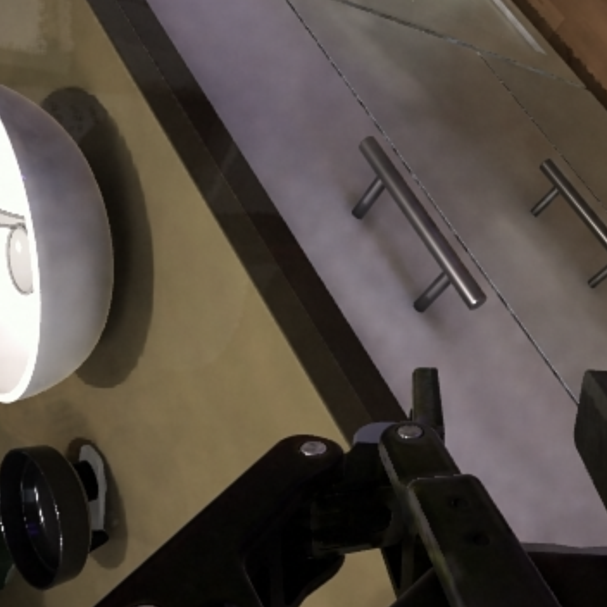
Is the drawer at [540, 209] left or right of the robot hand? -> Right.
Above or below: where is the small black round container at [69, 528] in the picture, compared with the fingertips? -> In the picture, the small black round container at [69, 528] is below the fingertips.
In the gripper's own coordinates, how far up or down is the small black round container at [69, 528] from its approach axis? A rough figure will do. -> Go 16 centimeters down.
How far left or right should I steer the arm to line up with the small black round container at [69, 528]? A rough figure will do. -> Probably 23 centimeters to the left.
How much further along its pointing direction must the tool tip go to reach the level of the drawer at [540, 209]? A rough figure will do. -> Around 41 centimeters forward.
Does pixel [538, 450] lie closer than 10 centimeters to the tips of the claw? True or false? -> False
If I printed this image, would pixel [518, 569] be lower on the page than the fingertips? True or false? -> True.
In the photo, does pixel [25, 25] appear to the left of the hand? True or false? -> True
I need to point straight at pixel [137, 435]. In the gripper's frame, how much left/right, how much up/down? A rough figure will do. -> The gripper should go 19 centimeters to the left and 11 centimeters down.
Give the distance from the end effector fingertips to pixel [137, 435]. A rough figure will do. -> My estimate: 28 centimeters.
